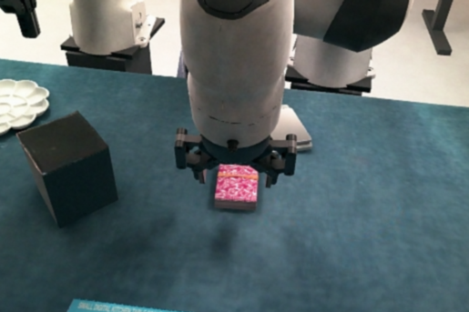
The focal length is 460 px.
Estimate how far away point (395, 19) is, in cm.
36.5
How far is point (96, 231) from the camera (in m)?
0.612
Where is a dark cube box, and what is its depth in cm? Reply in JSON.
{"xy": [88, 182], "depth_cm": 60.2}
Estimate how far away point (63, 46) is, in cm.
100.8
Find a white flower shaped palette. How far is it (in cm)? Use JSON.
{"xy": [10, 110], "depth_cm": 81.8}
